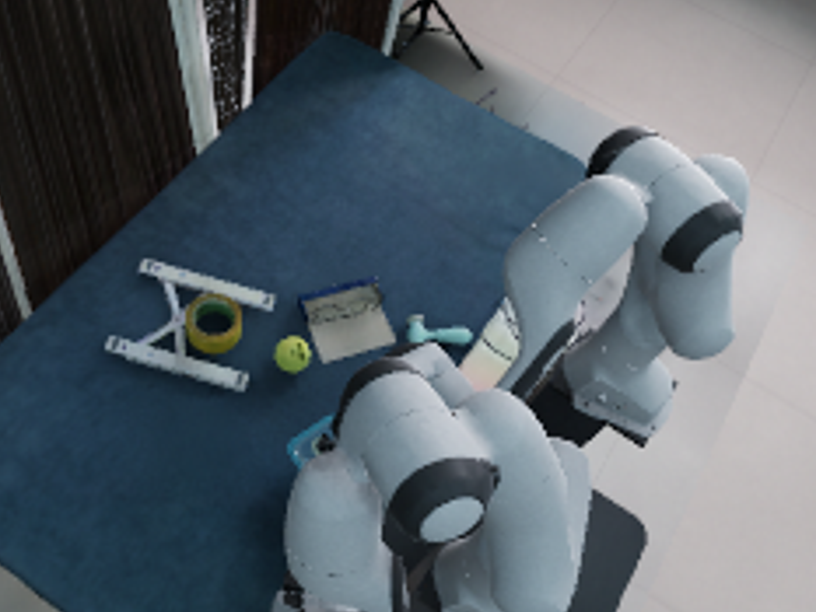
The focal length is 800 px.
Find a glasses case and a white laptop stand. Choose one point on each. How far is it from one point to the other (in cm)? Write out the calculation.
Glasses case: pixel (337, 333), depth ≈ 157.6 cm
White laptop stand: pixel (236, 292), depth ≈ 157.9 cm
Difference in the image plane ≈ 21.7 cm
Depth difference = 157.9 − 157.6 = 0.3 cm
Total distance = √(difference in the image plane² + depth difference²) = √(21.7² + 0.3²) = 21.7 cm
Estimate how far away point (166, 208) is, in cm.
168.1
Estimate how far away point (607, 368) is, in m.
1.474
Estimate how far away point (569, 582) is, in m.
1.003
